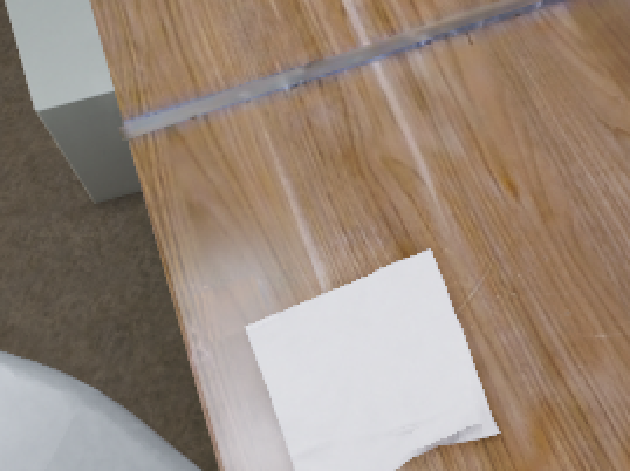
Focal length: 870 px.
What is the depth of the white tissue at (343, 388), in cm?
60.4
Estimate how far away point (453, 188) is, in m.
0.681
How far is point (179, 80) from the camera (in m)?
0.752
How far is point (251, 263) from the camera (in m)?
0.667
